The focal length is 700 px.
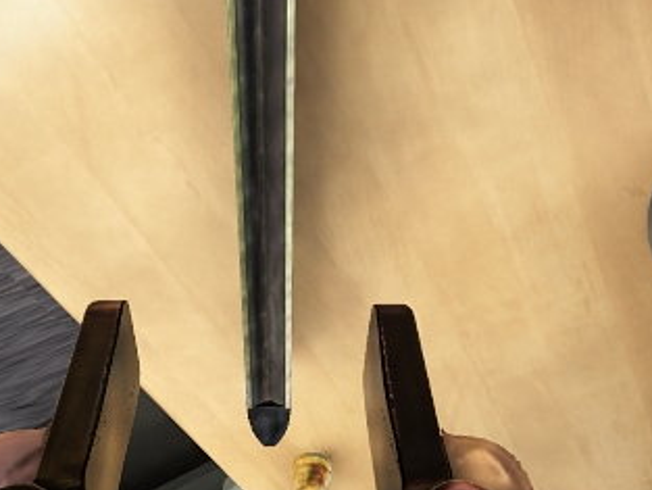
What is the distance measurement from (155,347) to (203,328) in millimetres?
22

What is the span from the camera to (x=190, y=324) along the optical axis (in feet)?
0.85

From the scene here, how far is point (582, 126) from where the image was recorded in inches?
8.54

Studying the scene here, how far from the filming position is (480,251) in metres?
0.25

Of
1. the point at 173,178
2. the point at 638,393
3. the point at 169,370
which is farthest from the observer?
the point at 638,393

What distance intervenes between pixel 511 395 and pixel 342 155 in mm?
138

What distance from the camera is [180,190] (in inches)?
8.74

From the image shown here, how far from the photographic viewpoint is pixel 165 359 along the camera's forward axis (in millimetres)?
271

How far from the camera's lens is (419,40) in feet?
0.64

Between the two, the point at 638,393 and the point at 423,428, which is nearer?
the point at 423,428

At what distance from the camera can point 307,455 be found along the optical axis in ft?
1.02

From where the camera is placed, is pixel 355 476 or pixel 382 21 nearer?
pixel 382 21

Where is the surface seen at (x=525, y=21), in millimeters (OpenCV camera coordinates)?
(54, -61, 195)

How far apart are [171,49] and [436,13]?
0.07m

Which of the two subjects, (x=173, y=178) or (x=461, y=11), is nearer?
(x=461, y=11)

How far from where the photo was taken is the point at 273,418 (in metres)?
0.23

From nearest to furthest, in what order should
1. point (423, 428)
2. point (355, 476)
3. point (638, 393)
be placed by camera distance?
point (423, 428)
point (638, 393)
point (355, 476)

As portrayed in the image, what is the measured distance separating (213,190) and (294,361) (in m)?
0.09

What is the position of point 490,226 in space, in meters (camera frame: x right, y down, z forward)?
(0.054, -0.006, 0.239)

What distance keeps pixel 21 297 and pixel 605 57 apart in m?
1.54

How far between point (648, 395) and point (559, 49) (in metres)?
0.17

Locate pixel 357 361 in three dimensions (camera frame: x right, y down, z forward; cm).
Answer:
(1.2, 4.6, 27.8)

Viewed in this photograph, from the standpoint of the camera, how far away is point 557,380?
0.29 metres
